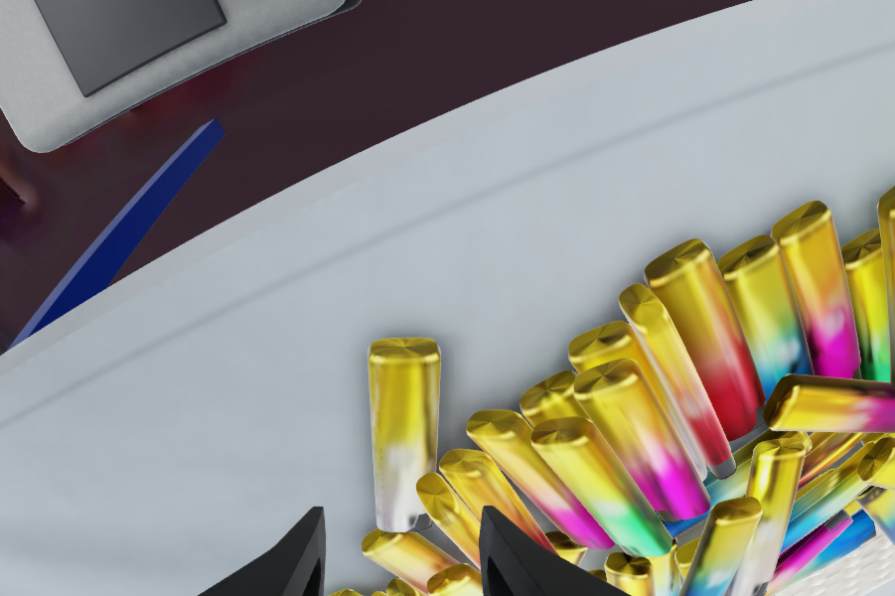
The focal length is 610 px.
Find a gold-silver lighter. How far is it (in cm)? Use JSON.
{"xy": [394, 452], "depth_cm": 19.2}
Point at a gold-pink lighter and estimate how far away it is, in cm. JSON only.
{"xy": [815, 289], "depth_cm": 15.3}
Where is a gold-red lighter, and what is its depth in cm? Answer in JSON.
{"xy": [704, 426], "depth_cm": 17.2}
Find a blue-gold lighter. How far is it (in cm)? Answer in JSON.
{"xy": [735, 533], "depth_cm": 19.1}
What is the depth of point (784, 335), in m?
0.163
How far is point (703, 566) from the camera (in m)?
0.205
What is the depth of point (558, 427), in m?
0.176
